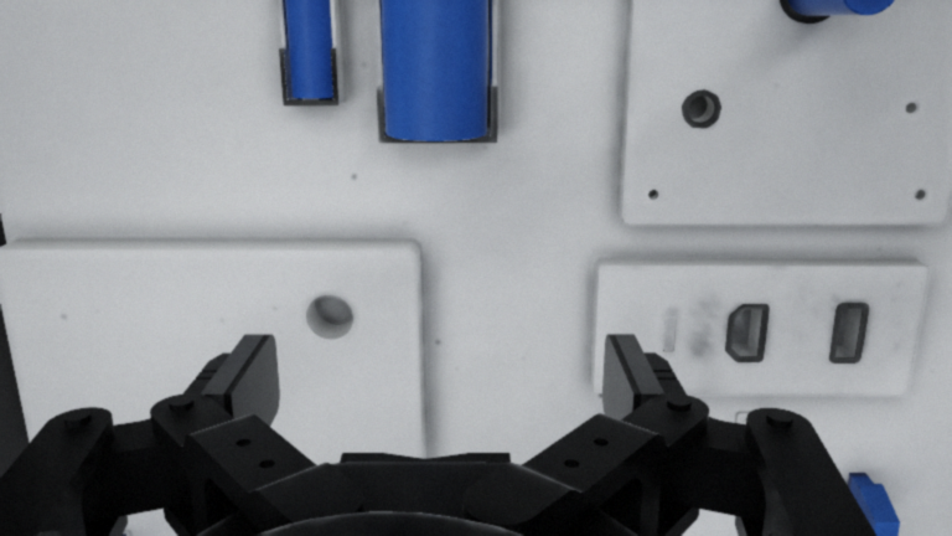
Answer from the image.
### Fingertips to the thin blue rod, what's the distance (inches)?
4.3 inches

### Tell the distance of the fingers tips to the large blue cylinder at (414, 47). [inches]
3.7 inches

### Question for the scene: gripper goes 2 inches ahead in its facing direction — is the point at (937, 514) still beyond it? Reply YES or NO.
YES

